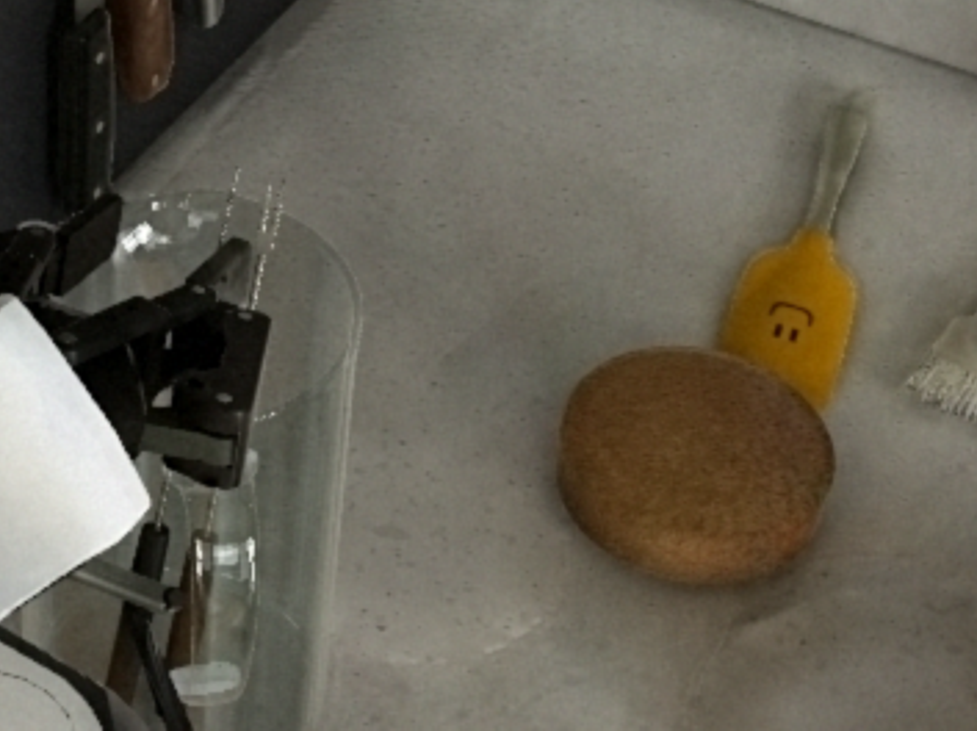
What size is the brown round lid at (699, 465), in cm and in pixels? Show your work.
Real size ≈ 11.7 cm
Edge pixels: (556, 465), (835, 465)
Size in the image = 835 − 556 = 279 px
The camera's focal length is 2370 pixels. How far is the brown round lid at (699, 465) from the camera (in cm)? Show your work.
Distance from the camera = focal length × real size ÷ size in the image = 2370 × 11.7 ÷ 279 = 99.4 cm
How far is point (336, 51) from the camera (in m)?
1.246
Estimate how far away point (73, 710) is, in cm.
49.1
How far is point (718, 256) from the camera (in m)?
1.135
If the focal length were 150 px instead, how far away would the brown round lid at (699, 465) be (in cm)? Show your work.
Distance from the camera = focal length × real size ÷ size in the image = 150 × 11.7 ÷ 279 = 6.3 cm
